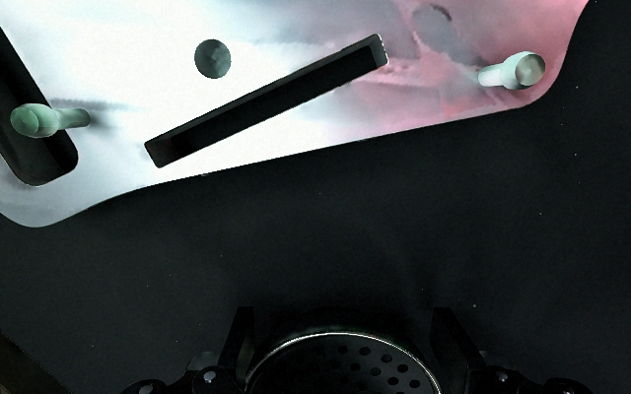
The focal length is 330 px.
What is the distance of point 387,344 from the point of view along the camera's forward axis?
5.23 inches

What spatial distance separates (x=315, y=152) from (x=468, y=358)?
10.2cm

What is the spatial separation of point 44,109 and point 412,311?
173mm

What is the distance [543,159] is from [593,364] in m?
0.121

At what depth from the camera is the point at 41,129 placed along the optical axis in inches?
4.03

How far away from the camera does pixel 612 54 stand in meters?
0.137

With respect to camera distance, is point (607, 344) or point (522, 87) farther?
point (607, 344)

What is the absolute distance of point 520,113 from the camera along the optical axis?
0.144 meters

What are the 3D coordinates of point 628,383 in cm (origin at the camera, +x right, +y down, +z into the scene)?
(17.1, 10.2, 18.2)

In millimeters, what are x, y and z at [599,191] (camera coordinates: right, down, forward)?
(131, -2, 153)

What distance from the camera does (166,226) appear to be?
0.529ft

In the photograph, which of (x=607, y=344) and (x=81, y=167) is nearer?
(x=81, y=167)

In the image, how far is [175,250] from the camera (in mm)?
165

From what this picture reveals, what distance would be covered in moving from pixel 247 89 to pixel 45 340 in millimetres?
179

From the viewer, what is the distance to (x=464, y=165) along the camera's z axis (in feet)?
0.495

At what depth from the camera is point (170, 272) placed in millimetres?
168

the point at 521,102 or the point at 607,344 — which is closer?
the point at 521,102
